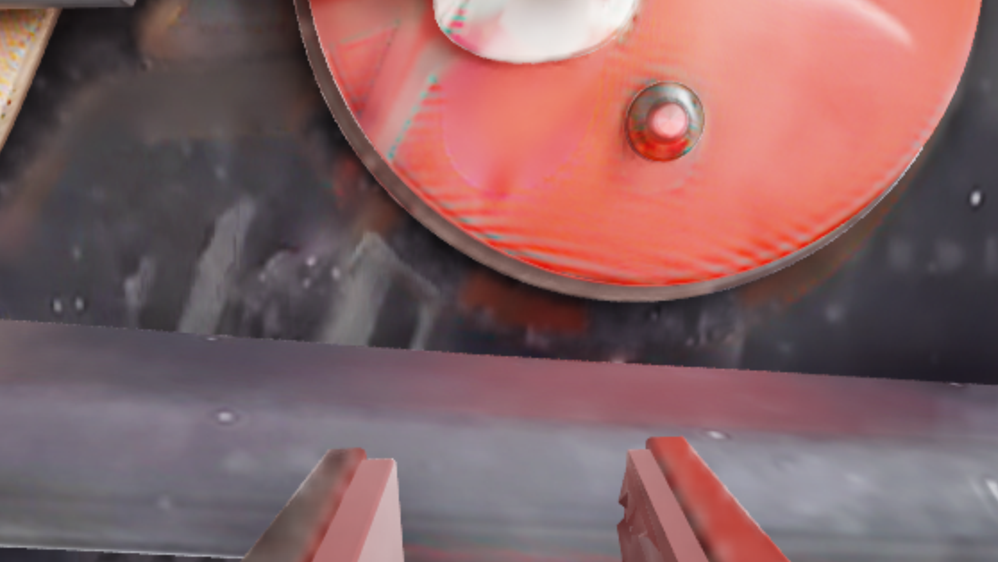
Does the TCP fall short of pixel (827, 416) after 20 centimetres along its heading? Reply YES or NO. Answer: NO
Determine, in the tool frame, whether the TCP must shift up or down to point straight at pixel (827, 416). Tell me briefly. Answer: Move the gripper down.
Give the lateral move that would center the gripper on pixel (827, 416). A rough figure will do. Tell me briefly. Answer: 6 centimetres right.
